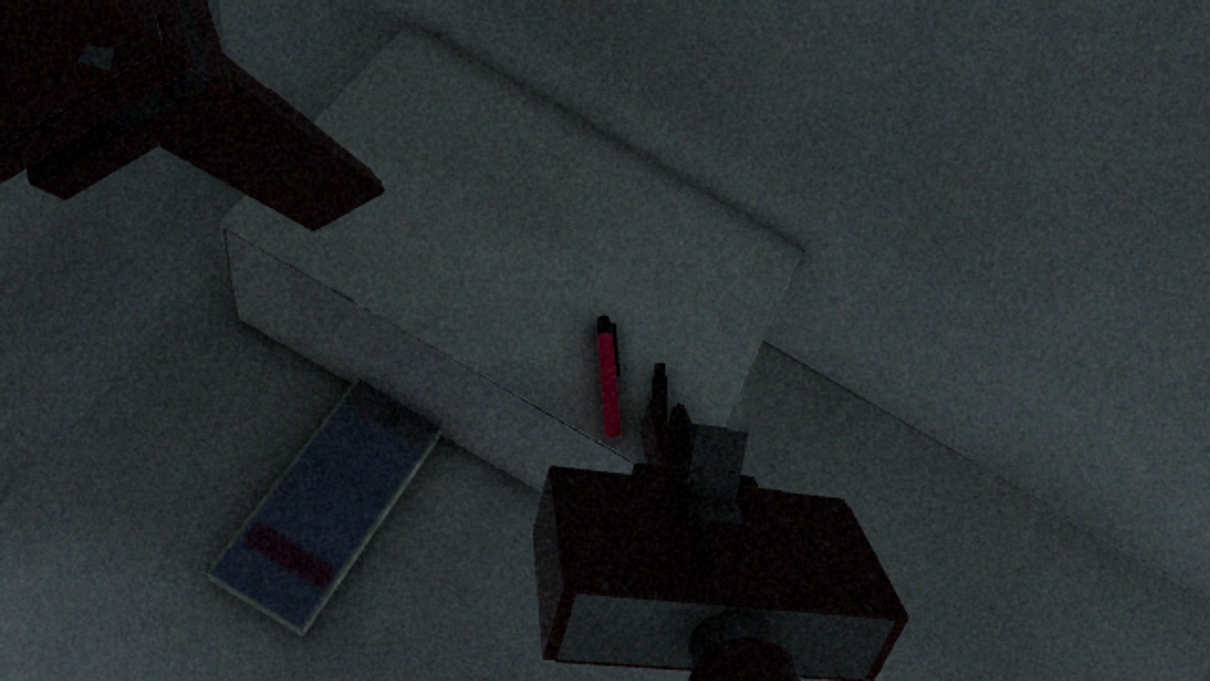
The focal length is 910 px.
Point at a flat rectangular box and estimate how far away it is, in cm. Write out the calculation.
Location: (314, 513)
Edges: (253, 605), (394, 399)
Size in the image = sqrt((394 - 253)^2 + (605 - 399)^2) = 250 px
Actual size: about 15.7 cm
Distance from the camera = focal length * actual size / size in the image = 910 * 15.7 / 250 = 57.1 cm
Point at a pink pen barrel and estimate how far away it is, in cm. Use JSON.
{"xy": [605, 335], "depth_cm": 56.7}
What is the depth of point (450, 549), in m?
0.62
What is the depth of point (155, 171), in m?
0.78
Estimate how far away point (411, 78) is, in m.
0.63
